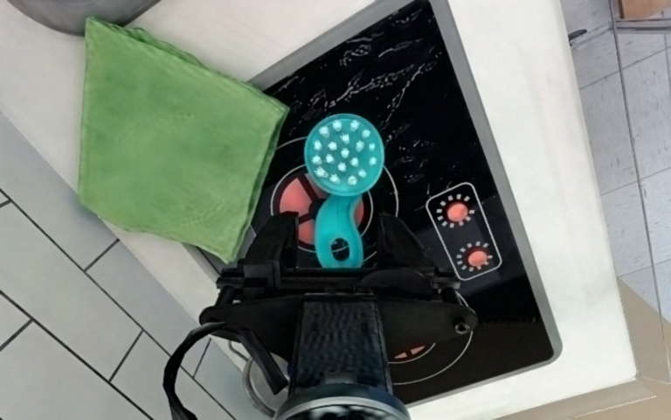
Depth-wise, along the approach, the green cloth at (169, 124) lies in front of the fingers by 0.020 metres.
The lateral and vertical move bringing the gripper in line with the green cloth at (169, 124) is 0.087 metres left and 0.053 metres up.
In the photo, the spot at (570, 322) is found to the right of the gripper.
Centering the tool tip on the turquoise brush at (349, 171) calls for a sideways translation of 0.006 metres right.
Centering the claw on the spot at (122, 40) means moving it 0.102 metres left and 0.092 metres up.
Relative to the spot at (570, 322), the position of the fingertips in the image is higher.
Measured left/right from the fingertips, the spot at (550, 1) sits 0.101 metres right.
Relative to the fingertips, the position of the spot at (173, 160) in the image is higher.
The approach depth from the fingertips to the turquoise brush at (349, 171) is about 0.008 metres.
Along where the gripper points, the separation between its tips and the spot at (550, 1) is 0.029 metres.
